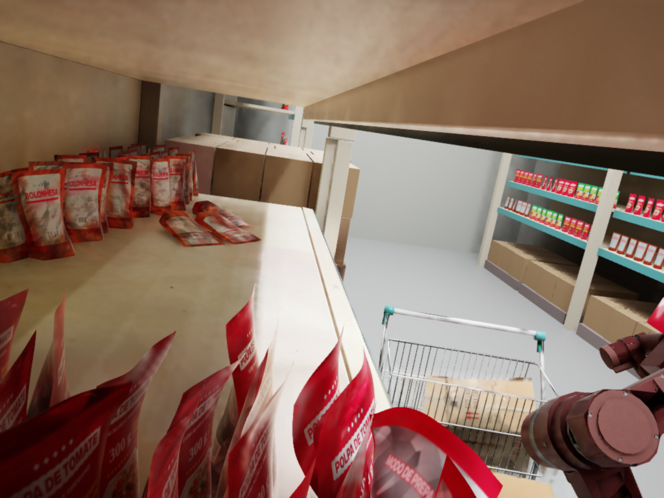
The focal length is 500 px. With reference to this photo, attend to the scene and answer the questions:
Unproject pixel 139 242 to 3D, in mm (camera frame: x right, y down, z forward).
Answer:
(-469, -15, 1216)

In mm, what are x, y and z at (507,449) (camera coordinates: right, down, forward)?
(645, 735, 1841)

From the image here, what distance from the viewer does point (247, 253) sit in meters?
1.28

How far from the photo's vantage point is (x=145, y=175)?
147.2 centimetres

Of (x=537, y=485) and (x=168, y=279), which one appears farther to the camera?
(x=537, y=485)

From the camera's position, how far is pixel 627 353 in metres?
1.13

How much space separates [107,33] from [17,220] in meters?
0.63

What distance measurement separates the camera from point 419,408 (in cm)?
210.0

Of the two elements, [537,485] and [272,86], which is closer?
[272,86]

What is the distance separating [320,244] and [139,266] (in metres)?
0.58

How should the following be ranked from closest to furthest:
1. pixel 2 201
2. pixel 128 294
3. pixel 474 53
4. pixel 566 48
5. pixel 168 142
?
pixel 566 48 < pixel 474 53 < pixel 128 294 < pixel 2 201 < pixel 168 142

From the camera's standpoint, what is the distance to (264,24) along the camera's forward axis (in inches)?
12.73

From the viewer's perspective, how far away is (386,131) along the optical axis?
0.69 meters

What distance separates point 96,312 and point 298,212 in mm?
1218

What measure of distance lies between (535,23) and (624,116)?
85mm

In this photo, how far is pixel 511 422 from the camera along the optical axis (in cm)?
181.6

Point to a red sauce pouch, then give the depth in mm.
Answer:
[354,487], 271 mm

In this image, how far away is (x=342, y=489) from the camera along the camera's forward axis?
0.30m
